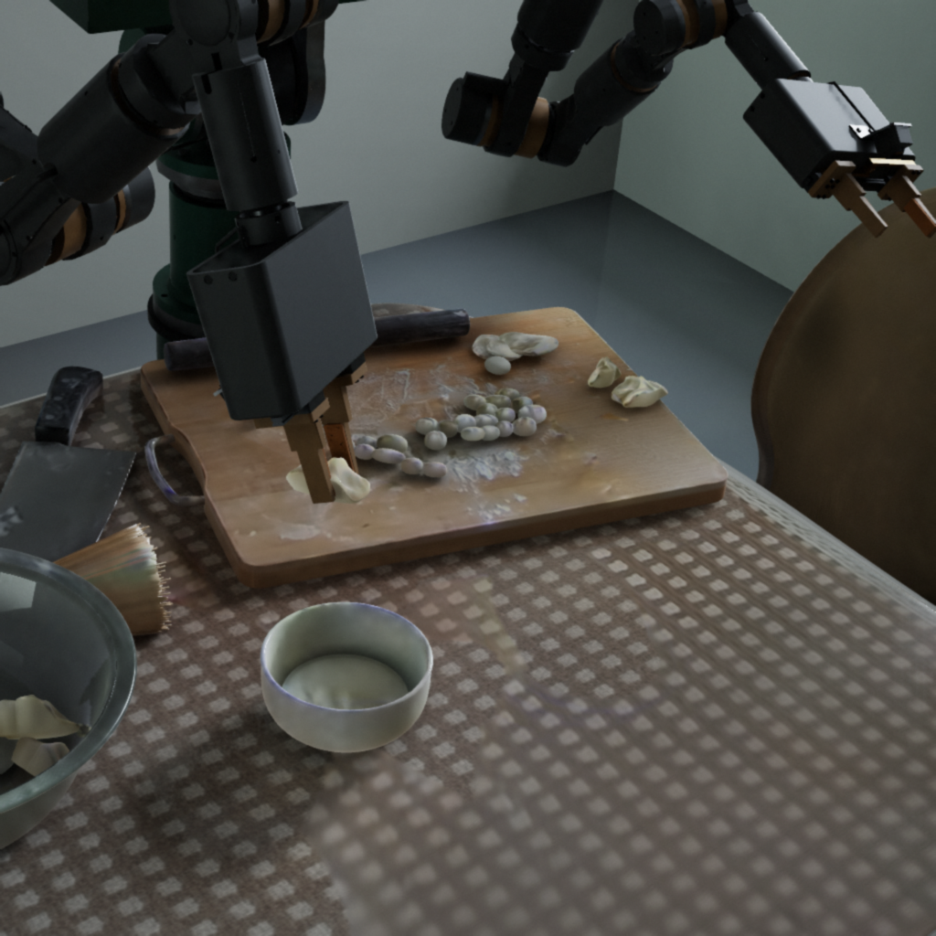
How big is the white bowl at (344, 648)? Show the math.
Physical size ≈ 10.4 cm
Edges: (261, 677), (430, 677)
Size in the image = 430 - 261 = 169 px
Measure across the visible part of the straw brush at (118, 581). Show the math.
Physical size ≈ 7.0 cm
Edges: (99, 540), (143, 635)
Size in the image = √((143 - 99)² + (635 - 540)²) = 105 px
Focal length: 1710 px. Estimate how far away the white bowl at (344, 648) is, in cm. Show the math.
Distance = focal length · physical size / size in the image = 1710 · 10.4 / 169 = 105.2 cm
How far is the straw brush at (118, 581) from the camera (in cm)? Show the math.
Distance = focal length · physical size / size in the image = 1710 · 7.0 / 105 = 114.0 cm
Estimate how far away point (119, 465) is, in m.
1.30
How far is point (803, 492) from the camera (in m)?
1.76
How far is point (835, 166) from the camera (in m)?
1.44
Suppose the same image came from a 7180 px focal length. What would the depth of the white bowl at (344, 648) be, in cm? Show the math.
Distance = focal length · physical size / size in the image = 7180 · 10.4 / 169 = 441.8 cm
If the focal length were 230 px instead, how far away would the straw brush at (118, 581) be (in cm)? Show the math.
Distance = focal length · physical size / size in the image = 230 · 7.0 / 105 = 15.3 cm
